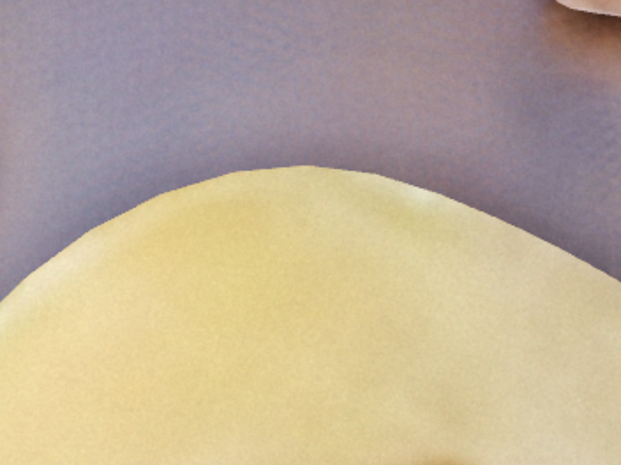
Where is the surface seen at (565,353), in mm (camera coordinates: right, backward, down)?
(16, -103, 8)

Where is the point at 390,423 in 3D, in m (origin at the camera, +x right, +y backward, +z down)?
(0.005, -0.100, 0.012)

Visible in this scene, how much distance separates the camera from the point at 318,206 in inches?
3.88

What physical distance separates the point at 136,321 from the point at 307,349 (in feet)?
0.03

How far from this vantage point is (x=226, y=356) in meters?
0.10

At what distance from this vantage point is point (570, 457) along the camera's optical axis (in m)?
0.10

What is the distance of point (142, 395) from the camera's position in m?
0.10

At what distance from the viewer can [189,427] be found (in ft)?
0.32

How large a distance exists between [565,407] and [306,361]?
0.02m

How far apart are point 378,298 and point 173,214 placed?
0.045 ft

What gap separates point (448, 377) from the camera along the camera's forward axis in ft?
0.33

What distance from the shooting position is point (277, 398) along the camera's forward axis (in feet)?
0.32

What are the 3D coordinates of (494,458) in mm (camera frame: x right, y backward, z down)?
(12, -102, 14)

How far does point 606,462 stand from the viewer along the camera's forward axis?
0.10 metres

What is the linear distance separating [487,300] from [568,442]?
1.1 cm

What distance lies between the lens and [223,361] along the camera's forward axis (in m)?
0.10
